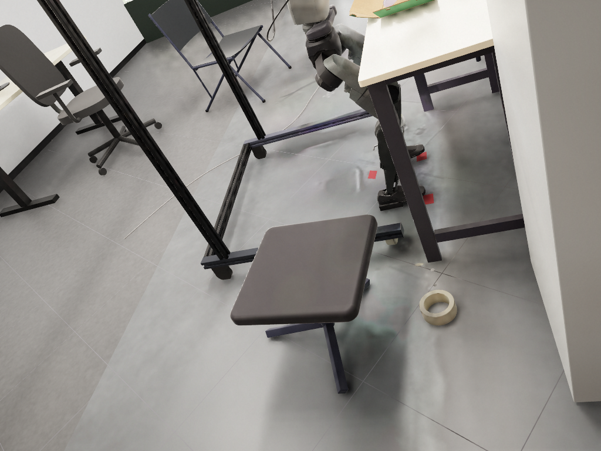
1. If you measured from the camera, how much farther would the stool located at (335, 268) be than the point at (536, 76)? Spell it out.
twenty-nine inches
2. Report the depth value at the point at (218, 427). Spell it out.
sixty-four inches
3. How far from the point at (528, 120) is the point at (536, 76)? Spell it out.
seven inches
4. What's the additional depth of the point at (215, 201) compared with the point at (586, 14)? Spell it out.
eighty-four inches
5. Say the depth of the point at (442, 256). Spell it out.
seventy-one inches
6. How far off is the point at (554, 47) from whoever took this picture? Spell it out.
twenty-six inches
7. Guess how far the point at (528, 120) is from the lens. Spell it out.
thirty-four inches
8. Estimate the true distance between the point at (586, 14) and the stool located at (335, 268). Spell it out.
thirty-seven inches
